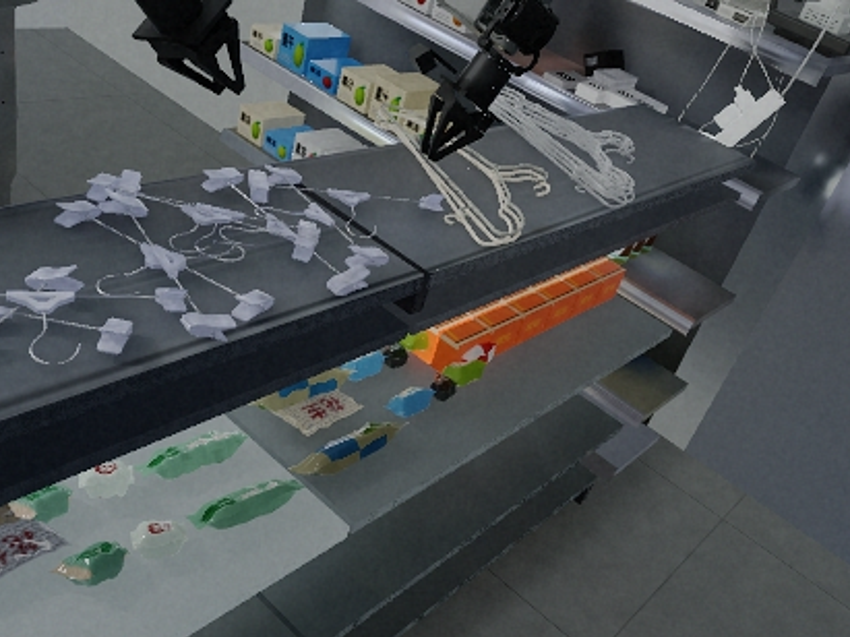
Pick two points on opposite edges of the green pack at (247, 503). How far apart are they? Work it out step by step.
Real size ≈ 18.3 cm
Endpoints: (192, 523), (301, 484)
Apparent size = √((301 - 192)² + (523 - 484)²) = 116 px
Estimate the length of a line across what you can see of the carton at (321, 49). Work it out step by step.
Real size ≈ 24.1 cm
Endpoints: (279, 49), (349, 49)
Apparent size = 349 - 279 = 70 px
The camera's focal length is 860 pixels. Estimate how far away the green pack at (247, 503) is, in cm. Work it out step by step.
Depth = focal length · real size / apparent size = 860 · 18.3 / 116 = 135.7 cm
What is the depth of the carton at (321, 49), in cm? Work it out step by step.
Depth = focal length · real size / apparent size = 860 · 24.1 / 70 = 296.1 cm
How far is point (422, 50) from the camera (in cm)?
111.2
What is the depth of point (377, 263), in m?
1.038
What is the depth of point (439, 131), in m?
1.164
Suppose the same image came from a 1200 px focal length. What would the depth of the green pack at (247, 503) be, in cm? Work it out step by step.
Depth = focal length · real size / apparent size = 1200 · 18.3 / 116 = 189.3 cm
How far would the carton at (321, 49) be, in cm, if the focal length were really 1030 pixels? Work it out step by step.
Depth = focal length · real size / apparent size = 1030 · 24.1 / 70 = 354.6 cm
